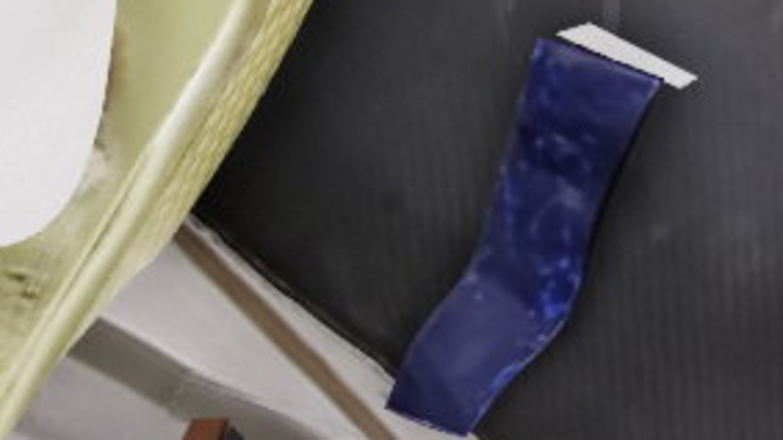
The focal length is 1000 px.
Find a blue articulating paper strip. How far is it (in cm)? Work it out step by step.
Location: (524, 283)
Opposite edges: (432, 428), (625, 41)
Size in the image = √((625 - 432)² + (428 - 41)²) = 432 px
Physical size ≈ 8.3 cm
Depth = focal length × physical size / size in the image = 1000 × 8.3 / 432 = 19.2 cm
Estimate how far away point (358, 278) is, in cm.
19.1
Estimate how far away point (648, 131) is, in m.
0.184
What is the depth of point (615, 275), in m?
0.190
